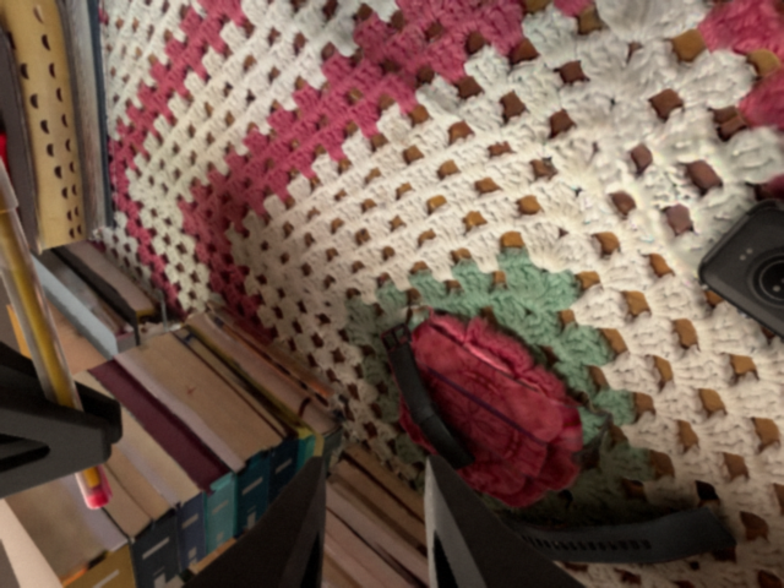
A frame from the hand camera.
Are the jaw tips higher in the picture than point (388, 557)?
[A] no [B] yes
[B]
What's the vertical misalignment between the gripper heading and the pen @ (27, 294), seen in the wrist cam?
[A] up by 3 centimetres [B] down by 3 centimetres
[A]
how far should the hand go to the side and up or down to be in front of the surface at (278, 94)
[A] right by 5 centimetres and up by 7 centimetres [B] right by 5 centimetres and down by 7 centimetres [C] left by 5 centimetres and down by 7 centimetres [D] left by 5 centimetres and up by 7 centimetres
[D]
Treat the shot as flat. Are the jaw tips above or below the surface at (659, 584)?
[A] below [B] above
[B]
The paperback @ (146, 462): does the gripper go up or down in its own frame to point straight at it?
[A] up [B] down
[B]
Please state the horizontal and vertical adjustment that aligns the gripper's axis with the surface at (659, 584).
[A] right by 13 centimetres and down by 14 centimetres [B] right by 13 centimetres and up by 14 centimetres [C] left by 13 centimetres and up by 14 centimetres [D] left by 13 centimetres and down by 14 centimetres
[A]
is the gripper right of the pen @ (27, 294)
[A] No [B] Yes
[B]
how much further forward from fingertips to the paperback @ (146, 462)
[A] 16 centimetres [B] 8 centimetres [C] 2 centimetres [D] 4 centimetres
[A]
